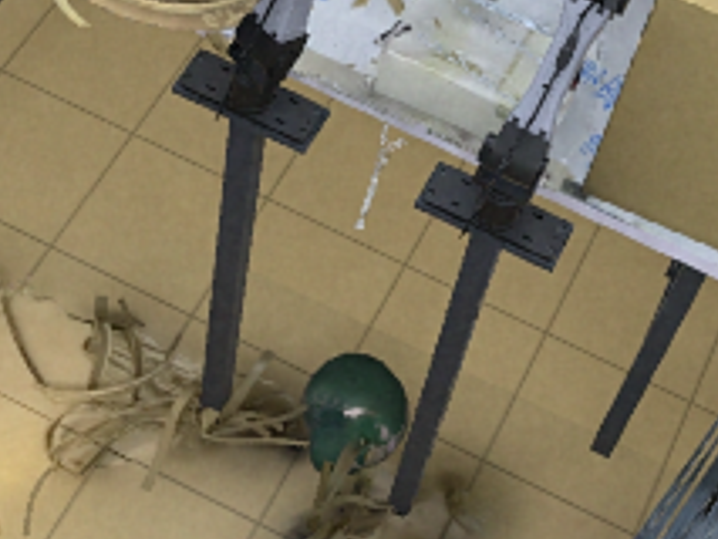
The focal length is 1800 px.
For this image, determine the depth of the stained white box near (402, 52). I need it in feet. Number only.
8.5

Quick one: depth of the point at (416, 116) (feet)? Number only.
8.7

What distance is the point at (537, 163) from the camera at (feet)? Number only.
7.7

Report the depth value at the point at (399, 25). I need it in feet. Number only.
8.6

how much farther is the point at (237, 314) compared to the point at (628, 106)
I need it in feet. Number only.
2.0

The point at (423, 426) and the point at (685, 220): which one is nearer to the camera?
point at (685, 220)

